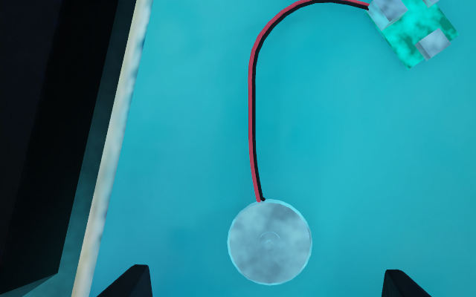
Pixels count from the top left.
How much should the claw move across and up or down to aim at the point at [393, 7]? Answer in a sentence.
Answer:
To face the point at [393, 7] head-on, the hand should translate 0.04 m right and 0.03 m up.
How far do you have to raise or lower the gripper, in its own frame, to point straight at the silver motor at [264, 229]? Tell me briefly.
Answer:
Go 0.02 m down.
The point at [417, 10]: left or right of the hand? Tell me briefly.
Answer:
Measured against the claw, the point at [417, 10] lies right.
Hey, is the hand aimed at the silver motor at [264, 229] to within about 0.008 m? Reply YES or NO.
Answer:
NO
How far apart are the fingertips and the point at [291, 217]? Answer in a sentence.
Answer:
The gap between the jaw tips and the point at [291, 217] is about 0.05 m.
